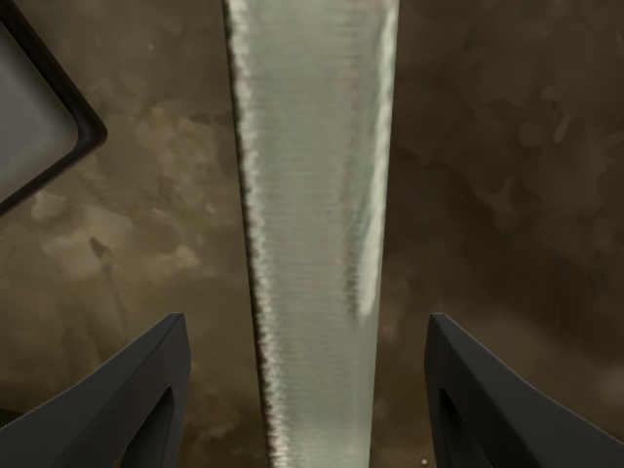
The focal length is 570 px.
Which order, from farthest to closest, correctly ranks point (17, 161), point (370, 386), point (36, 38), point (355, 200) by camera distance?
point (36, 38) > point (17, 161) > point (370, 386) > point (355, 200)

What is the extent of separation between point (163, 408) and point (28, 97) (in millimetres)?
797

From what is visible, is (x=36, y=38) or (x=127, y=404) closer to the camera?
(x=127, y=404)

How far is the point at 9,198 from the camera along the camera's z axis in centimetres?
89.4

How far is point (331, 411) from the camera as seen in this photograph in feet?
0.363

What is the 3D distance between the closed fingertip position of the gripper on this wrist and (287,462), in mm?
27

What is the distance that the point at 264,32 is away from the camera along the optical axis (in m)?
0.071

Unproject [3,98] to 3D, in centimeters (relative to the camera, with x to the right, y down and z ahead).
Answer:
(-41.9, -18.3, 77.3)

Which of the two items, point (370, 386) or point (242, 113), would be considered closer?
point (242, 113)

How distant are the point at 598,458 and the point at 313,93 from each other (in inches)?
2.18

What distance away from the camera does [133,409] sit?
0.085 meters

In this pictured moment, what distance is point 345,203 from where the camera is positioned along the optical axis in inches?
3.34

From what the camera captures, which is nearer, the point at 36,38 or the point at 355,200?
the point at 355,200

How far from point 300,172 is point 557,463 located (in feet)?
0.159

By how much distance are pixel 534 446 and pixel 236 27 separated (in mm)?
62

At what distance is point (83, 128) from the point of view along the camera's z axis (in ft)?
2.845

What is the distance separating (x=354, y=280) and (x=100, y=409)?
0.042 meters

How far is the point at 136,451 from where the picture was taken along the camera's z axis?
0.330 ft

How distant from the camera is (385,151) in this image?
81mm

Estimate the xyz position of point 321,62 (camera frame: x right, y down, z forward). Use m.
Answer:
(0.001, -0.022, 0.073)

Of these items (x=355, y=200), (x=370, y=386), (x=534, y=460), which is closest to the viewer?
(x=534, y=460)

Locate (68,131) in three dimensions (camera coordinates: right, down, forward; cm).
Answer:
(-34.6, -14.6, 81.1)

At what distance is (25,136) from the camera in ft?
2.572

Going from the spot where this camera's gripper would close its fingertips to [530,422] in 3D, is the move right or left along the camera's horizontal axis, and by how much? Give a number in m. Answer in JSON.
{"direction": "right", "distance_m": 0.028}

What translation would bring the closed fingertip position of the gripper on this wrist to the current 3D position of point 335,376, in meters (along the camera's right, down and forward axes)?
(0.005, 0.005, -0.012)

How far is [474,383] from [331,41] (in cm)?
5.3

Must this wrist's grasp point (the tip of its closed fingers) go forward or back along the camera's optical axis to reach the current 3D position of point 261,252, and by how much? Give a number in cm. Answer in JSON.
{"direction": "back", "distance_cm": 2.8}
